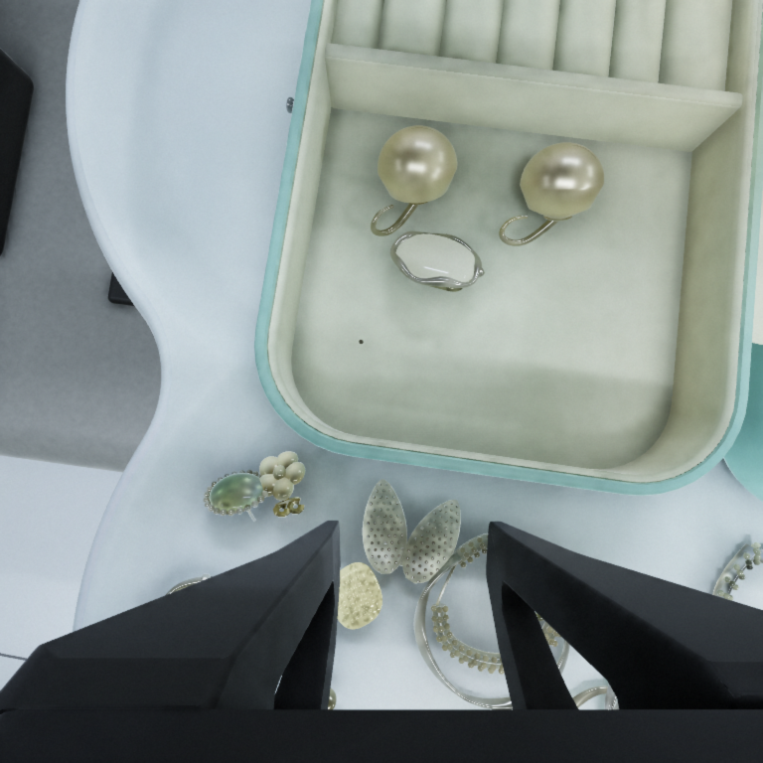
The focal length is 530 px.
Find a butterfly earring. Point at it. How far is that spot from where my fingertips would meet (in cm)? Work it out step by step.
Where the fingertips would meet: at (413, 546), depth ≈ 12.1 cm
Butterfly earring: at (429, 536), depth ≈ 13.4 cm
Ahead = object depth − fingertip depth = 13.4 − 12.1 = 1.3 cm
Right of the fingertips ≈ 0.5 cm
Down from the fingertips ≈ 0.2 cm
Distance = √(ahead² + right² + down²) = √(1.3² + 0.5² + 0.2²) = 1.4 cm
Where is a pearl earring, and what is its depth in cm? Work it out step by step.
Location: (420, 180)
Opposite edges: (380, 178), (448, 186)
Span in pixels = √((448 − 380)² + (186 − 178)²) = 68 px
Physical span ≈ 1.7 cm
Depth = focal length × physical span / span in pixels = 530 × 1.7 / 68 = 13.2 cm
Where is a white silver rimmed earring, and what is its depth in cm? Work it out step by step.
Location: (420, 258)
Opposite edges: (390, 248), (484, 271)
Span in pixels = √((484 − 390)² + (271 − 248)²) = 97 px
Physical span ≈ 2.4 cm
Depth = focal length × physical span / span in pixels = 530 × 2.4 / 97 = 13.1 cm
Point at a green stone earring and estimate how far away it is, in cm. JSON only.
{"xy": [228, 496], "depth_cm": 13.1}
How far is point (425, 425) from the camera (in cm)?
13.5
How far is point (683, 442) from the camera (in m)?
0.123
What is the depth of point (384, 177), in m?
0.129
